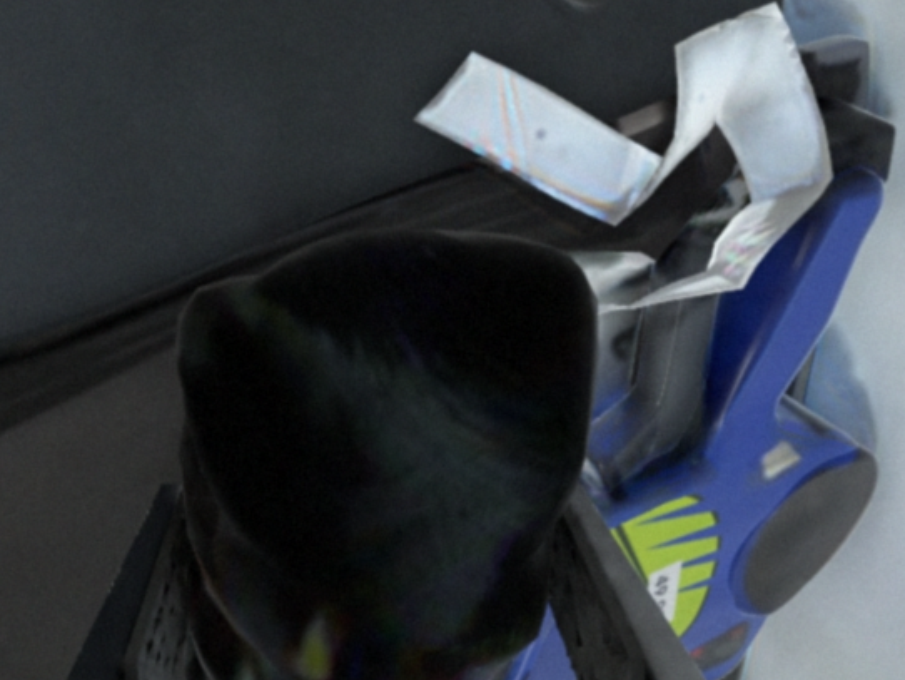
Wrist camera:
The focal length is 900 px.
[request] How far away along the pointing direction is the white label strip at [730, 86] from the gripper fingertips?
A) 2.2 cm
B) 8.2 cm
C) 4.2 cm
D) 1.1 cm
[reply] B) 8.2 cm
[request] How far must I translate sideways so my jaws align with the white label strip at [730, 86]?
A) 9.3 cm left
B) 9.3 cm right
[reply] B) 9.3 cm right
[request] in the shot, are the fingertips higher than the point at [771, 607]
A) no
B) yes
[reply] B) yes
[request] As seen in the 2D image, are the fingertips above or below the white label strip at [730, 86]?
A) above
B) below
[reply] B) below
